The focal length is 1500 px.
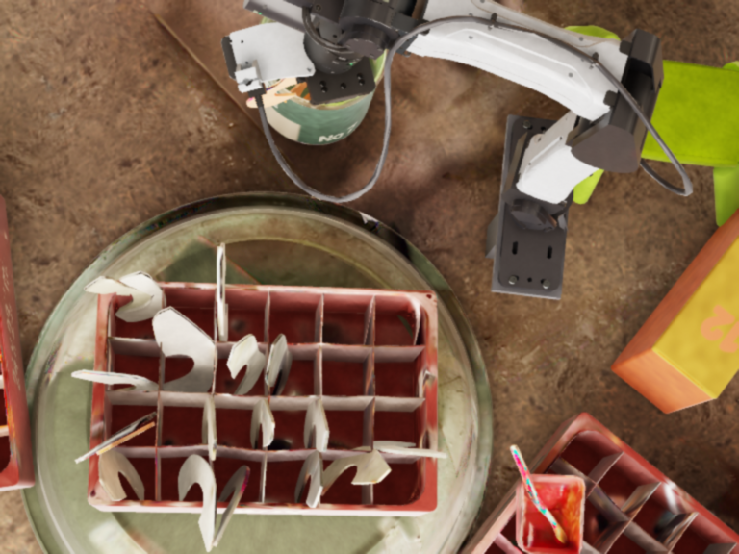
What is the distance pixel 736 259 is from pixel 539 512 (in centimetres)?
37.9

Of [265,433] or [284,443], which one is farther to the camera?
[284,443]

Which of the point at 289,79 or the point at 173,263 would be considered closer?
the point at 289,79

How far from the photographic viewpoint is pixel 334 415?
5.625 ft

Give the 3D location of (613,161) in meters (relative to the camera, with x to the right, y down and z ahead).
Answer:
(0.221, -0.105, 1.353)

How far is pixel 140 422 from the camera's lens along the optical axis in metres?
1.564

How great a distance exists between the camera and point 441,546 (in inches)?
71.48

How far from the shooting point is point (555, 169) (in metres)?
1.496

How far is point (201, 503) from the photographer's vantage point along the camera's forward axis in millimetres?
1575

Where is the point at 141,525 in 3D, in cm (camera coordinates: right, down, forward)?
(-25.6, 28.0, 168.2)

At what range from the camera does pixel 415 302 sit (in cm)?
165.9

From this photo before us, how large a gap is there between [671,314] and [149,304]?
2.030ft

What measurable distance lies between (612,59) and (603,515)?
790mm

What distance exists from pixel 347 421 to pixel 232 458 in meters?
0.138

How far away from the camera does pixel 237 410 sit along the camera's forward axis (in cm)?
170.4

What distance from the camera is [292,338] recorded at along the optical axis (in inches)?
68.07

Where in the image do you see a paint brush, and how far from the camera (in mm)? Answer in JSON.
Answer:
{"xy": [530, 487], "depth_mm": 1732}

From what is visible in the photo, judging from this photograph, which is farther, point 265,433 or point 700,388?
point 700,388
